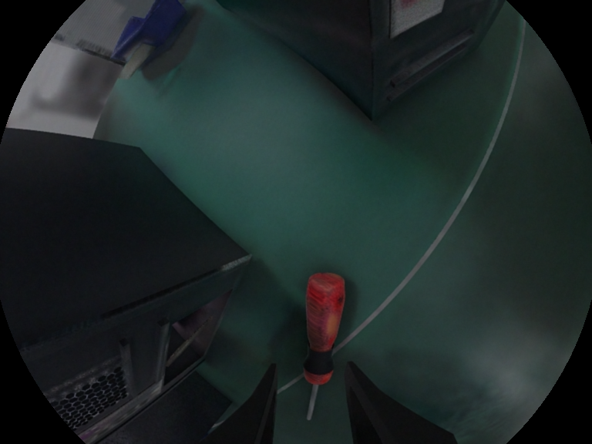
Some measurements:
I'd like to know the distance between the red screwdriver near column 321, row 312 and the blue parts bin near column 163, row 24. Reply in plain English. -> Estimated: 18.2 inches.
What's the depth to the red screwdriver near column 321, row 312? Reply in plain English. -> 5.4 inches.
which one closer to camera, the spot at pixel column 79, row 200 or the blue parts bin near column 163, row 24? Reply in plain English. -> The spot at pixel column 79, row 200 is nearer the lens.
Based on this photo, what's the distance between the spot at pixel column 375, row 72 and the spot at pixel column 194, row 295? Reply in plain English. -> I'd say 6.6 inches.
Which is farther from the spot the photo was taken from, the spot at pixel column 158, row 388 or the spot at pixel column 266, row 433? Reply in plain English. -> Probably the spot at pixel column 158, row 388.
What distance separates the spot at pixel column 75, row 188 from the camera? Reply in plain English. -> It's roughly 3.6 inches from the lens.
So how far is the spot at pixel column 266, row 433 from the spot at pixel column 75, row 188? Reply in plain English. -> Around 7.7 inches.
